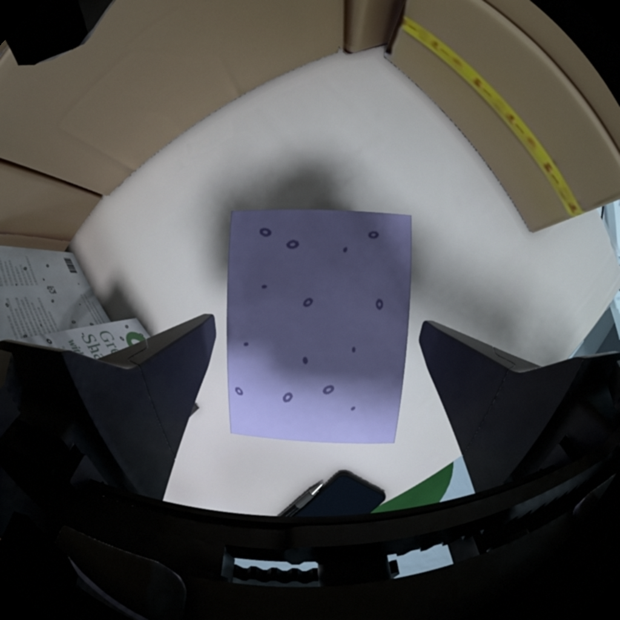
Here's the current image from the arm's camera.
distance the point at 153,96 to the lilac dotted box at 312,342:
27 cm.
the lilac dotted box at 312,342 distance from viewpoint:
12 cm.
which nearer the point at 412,359 vs the point at 458,372:
The point at 458,372.
estimated depth of the point at 284,293:
12 cm.
point-to-point distance the point at 524,181–the point at 285,100:
27 cm.
